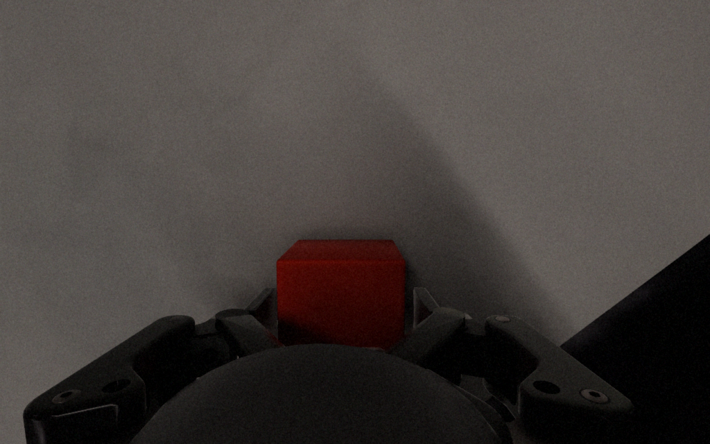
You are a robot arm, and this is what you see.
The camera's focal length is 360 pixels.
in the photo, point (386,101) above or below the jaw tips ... above
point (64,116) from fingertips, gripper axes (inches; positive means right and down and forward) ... -6.0, -3.9, +0.6
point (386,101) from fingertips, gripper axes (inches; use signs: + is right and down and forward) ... +0.9, -4.2, +0.6
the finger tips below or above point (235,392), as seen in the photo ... above
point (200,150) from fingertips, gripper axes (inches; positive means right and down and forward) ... -3.1, -3.2, +0.6
